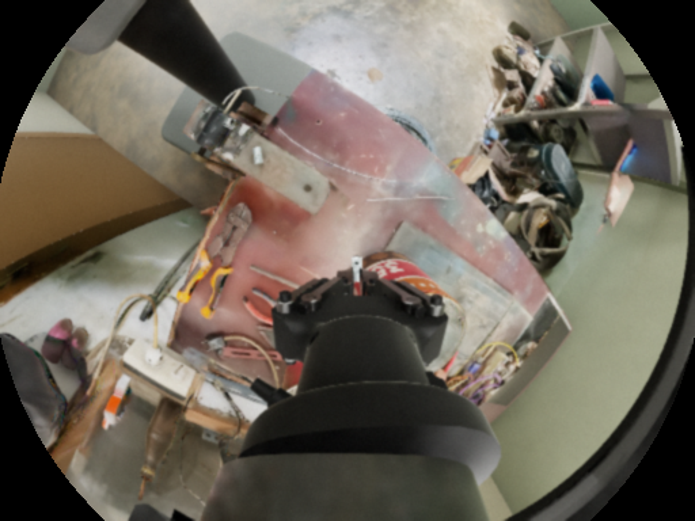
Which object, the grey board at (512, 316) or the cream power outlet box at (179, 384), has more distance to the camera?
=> grey board
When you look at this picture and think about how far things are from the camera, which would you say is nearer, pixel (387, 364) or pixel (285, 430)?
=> pixel (285, 430)
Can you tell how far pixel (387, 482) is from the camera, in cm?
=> 2.4
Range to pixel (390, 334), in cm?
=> 8.2
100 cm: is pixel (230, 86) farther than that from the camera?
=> no
